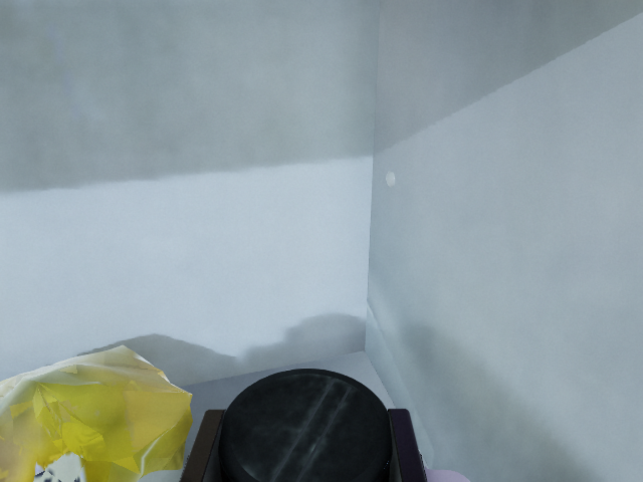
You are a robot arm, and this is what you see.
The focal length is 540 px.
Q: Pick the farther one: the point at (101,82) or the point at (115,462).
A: The point at (101,82).
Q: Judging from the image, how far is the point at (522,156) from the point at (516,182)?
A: 0.011 m.
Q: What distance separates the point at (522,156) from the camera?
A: 0.214 m.
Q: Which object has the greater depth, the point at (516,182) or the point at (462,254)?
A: The point at (462,254).
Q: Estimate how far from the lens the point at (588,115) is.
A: 0.178 m.
